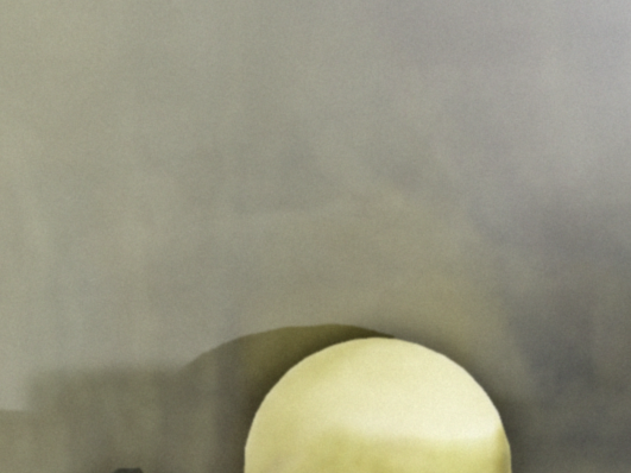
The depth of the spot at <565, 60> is 106 millimetres.
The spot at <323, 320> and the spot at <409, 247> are 15 millimetres apart.
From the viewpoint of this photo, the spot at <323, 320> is 123 millimetres away.
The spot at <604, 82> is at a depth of 107 millimetres.
